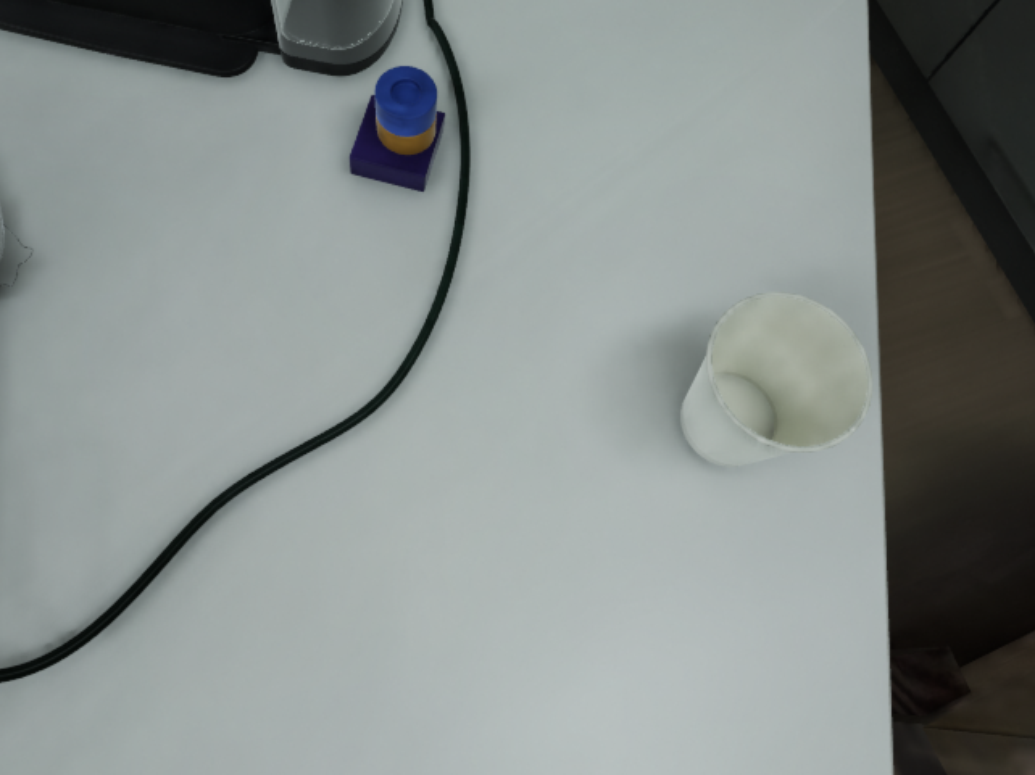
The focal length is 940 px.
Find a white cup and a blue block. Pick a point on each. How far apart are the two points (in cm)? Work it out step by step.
White cup: pixel (748, 393), depth ≈ 60.4 cm
Blue block: pixel (397, 110), depth ≈ 59.3 cm
Offset across the image ≈ 28.8 cm
Depth offset = 60.4 - 59.3 = 1.1 cm
Total distance = √(offset across the image² + depth offset²) = √(28.8² + 1.1²) = 28.8 cm
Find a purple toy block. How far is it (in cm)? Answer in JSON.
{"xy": [403, 171], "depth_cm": 63.1}
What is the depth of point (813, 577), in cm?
57.0
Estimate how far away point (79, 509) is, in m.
0.558
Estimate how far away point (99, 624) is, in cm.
50.5
